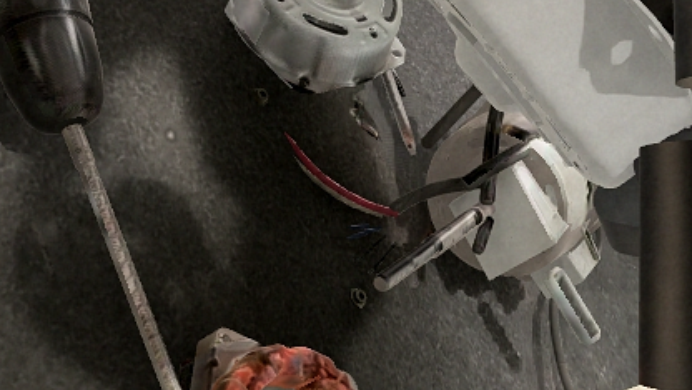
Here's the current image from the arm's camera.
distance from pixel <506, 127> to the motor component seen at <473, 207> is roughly 40 millimeters
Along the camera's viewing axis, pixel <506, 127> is 482 millimeters out.
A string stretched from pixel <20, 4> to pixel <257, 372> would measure 148 millimeters.
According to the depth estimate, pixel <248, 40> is 487 millimeters from the camera.
